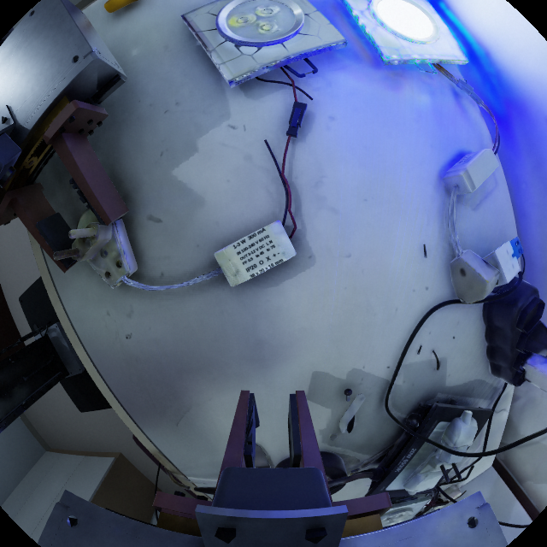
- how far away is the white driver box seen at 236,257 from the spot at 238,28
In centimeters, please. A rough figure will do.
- 15 centimetres.
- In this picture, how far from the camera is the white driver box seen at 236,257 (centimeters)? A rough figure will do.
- 13 centimetres.
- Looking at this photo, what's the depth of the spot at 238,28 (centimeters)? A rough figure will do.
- 10 centimetres.
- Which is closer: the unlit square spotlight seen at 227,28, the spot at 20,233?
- The unlit square spotlight seen at 227,28.
